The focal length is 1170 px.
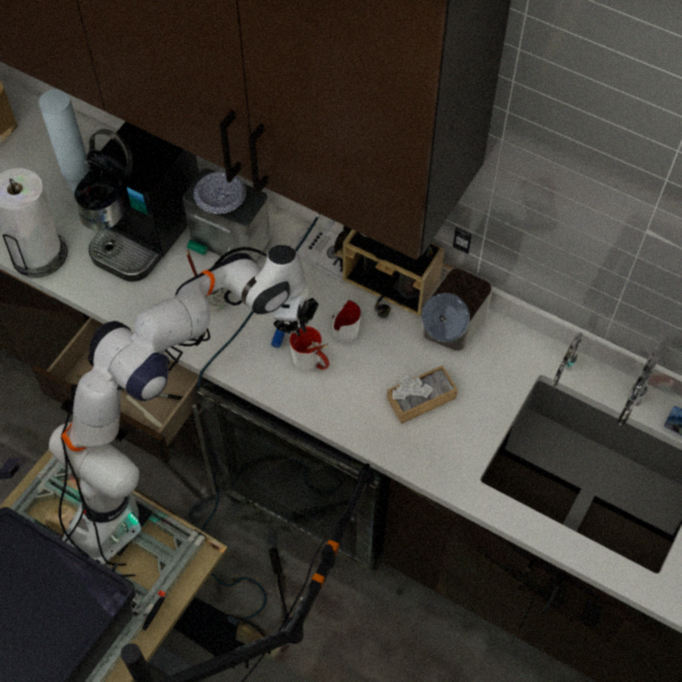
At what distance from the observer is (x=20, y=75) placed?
3.868 metres

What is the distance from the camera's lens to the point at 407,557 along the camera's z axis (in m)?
3.704

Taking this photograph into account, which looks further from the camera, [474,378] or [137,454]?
[137,454]

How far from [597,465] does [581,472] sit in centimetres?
5.5

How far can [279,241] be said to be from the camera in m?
3.589

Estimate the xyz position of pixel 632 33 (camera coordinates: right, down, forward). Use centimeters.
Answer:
(60.0, -63.3, 240.1)

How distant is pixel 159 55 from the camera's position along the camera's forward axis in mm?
2727

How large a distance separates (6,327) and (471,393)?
5.561ft

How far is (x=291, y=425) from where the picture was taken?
3.330 metres

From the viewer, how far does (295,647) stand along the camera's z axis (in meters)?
3.826

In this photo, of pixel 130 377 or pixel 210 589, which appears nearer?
pixel 130 377

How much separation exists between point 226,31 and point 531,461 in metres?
1.618

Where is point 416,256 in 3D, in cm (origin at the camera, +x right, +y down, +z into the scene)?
(18.1, -20.5, 281.7)

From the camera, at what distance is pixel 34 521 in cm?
319.4

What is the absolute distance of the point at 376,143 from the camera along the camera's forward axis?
8.357ft

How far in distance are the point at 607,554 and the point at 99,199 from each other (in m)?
1.704

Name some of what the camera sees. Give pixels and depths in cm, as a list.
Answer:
- mini fridge door (305, 490): 355.5 cm
- coffee maker drip tray (107, 249): 352.6 cm
- black coffee maker (144, 203): 332.7 cm
- wooden organizer (424, 273): 329.4 cm

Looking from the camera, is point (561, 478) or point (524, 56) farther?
point (561, 478)
